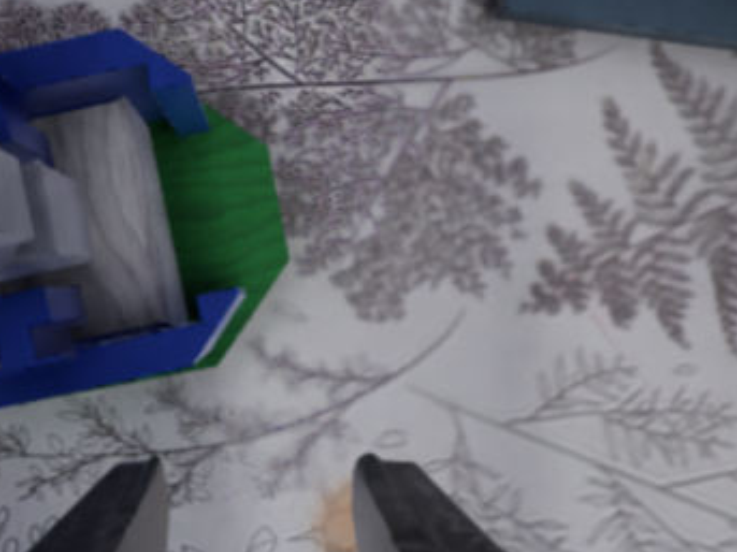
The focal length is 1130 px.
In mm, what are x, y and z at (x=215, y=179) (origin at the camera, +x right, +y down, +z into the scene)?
(-35, -22, 256)

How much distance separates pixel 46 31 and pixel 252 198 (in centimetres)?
6.7

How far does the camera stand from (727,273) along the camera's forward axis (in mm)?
281

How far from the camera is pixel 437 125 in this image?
0.904ft

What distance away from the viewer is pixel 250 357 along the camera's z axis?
271 mm

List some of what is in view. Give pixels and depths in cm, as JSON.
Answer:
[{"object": "blue panel", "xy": [56, 366], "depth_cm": 19.4}]

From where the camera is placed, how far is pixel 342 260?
273 mm

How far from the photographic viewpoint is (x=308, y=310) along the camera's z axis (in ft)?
0.893

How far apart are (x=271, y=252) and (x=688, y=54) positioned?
0.364 ft

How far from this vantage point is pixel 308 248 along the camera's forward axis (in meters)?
0.272

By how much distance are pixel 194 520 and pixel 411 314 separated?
0.072 m

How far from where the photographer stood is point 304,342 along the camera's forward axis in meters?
0.272

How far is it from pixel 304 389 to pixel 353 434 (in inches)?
0.63

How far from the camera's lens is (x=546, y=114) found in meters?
0.278

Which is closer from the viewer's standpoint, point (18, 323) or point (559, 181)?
point (18, 323)

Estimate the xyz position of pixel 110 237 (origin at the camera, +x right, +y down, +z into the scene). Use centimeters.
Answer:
(-4.8, -0.7, 21.0)

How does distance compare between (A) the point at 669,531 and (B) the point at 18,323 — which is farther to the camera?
(A) the point at 669,531
